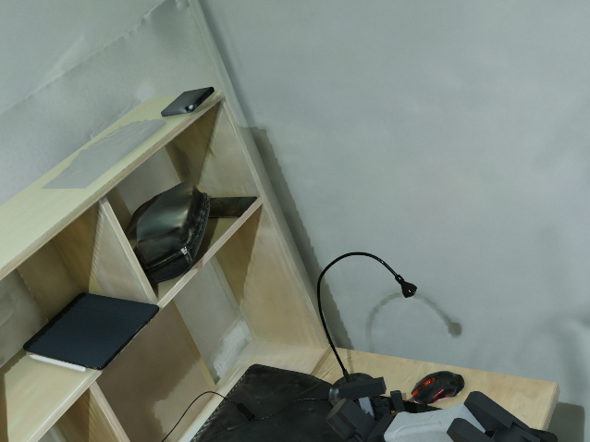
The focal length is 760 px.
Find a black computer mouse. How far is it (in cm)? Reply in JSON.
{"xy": [448, 379], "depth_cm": 169.0}
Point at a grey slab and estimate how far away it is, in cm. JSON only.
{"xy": [83, 172], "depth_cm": 153.2}
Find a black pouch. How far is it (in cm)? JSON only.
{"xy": [170, 247], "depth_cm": 152.9}
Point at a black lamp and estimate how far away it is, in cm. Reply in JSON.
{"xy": [335, 393], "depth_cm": 178.9}
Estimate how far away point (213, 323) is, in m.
2.066
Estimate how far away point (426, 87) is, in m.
1.829
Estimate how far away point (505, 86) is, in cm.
171.5
